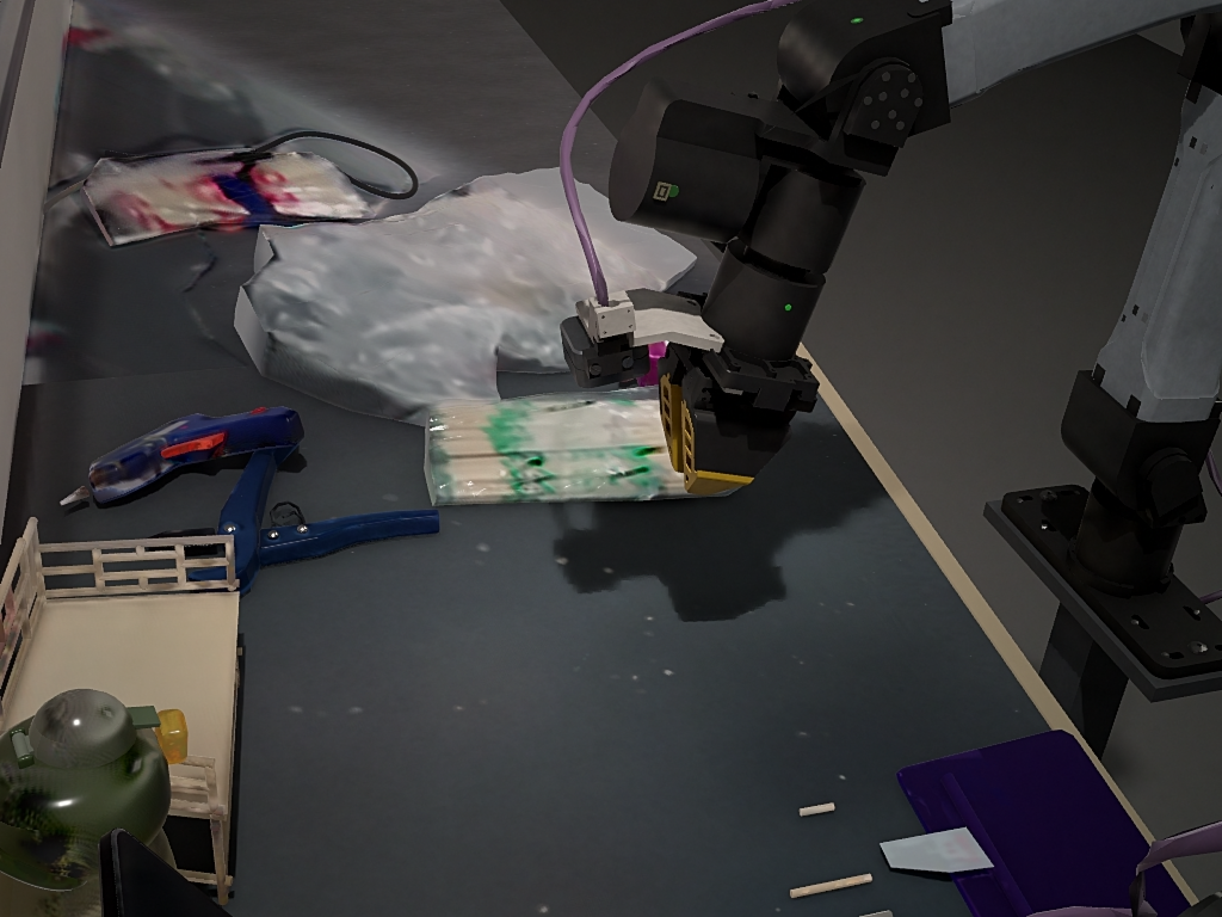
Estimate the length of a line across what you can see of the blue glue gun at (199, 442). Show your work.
Physical size ≈ 14.6 cm
Opposite edges: (89, 475), (298, 414)
Size in pixels = √((298 − 89)² + (475 − 414)²) = 218 px
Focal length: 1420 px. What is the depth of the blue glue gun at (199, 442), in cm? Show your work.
Distance = focal length × physical size ÷ size in pixels = 1420 × 14.6 ÷ 218 = 95.1 cm
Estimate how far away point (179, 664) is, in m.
0.765
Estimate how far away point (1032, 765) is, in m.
0.828
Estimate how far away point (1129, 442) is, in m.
0.869
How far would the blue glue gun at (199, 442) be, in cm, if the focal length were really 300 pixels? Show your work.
Distance = focal length × physical size ÷ size in pixels = 300 × 14.6 ÷ 218 = 20.1 cm
